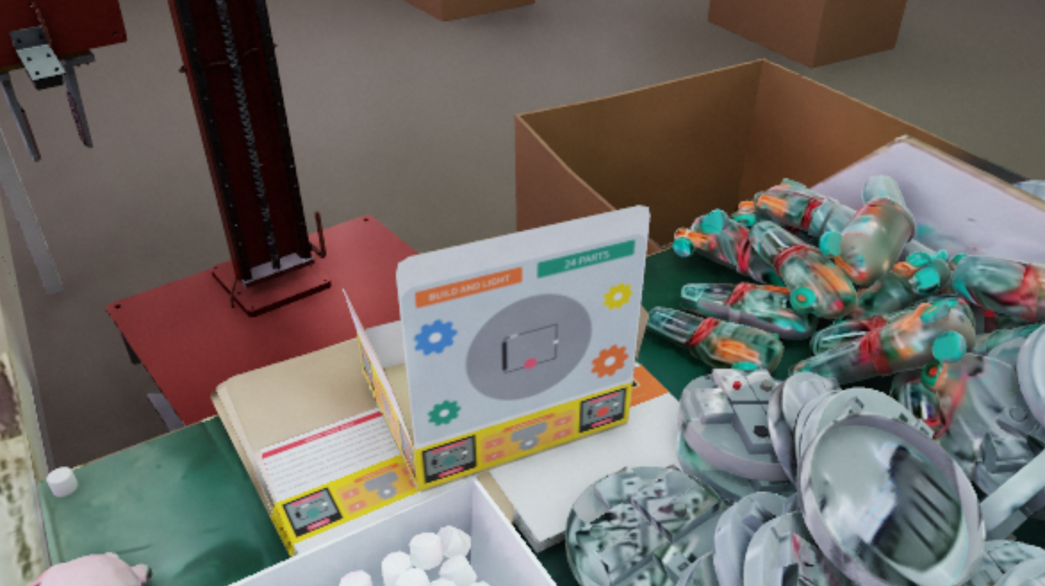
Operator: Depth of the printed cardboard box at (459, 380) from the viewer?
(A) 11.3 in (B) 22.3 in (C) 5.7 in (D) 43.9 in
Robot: B
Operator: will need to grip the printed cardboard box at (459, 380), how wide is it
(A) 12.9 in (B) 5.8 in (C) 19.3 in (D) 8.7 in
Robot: D
